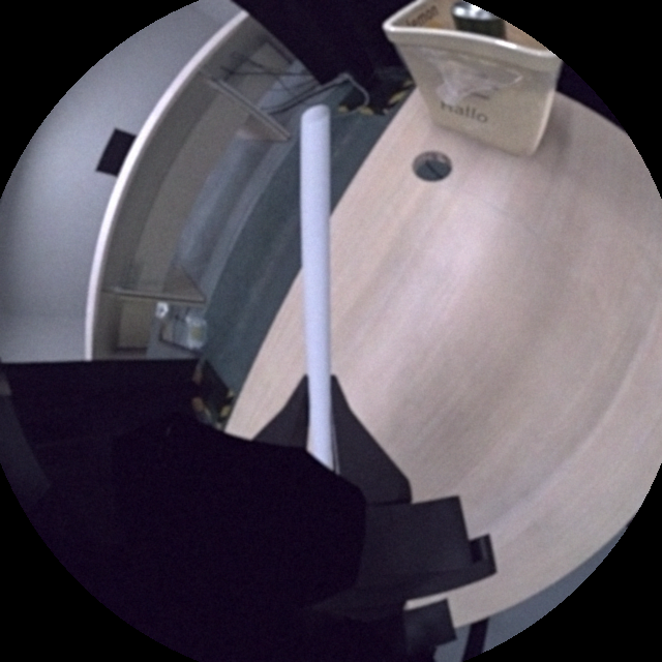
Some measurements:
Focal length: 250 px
Check: the white drinking straw located at (x=319, y=380) nearer than 2 in to camera? -> No.
How far away from the viewer does the spot at pixel (x=555, y=335) sit? Roughly is fine. -> The distance between the lens and the spot at pixel (x=555, y=335) is 7 in.
Which sits in front relative to the camera, the spot at pixel (x=357, y=217) or the spot at pixel (x=261, y=359)? -> From the camera's viewpoint, the closer of the spot at pixel (x=357, y=217) and the spot at pixel (x=261, y=359) is the spot at pixel (x=357, y=217).
In this image, which is closer: the spot at pixel (x=472, y=220) or the spot at pixel (x=358, y=221)? -> Looking at the spot at pixel (x=472, y=220) and the spot at pixel (x=358, y=221), what sits nearer the lens is the spot at pixel (x=472, y=220).
Now find how far the spot at pixel (x=472, y=220) is from the spot at pixel (x=261, y=359). Roughly is fine. -> The segment joining the spot at pixel (x=261, y=359) and the spot at pixel (x=472, y=220) has a length of 13 in.
What is the direct line distance between the spot at pixel (x=499, y=214) and the white drinking straw located at (x=319, y=380)? Roughly is fine. -> The Euclidean distance from the spot at pixel (x=499, y=214) to the white drinking straw located at (x=319, y=380) measures 9 in.
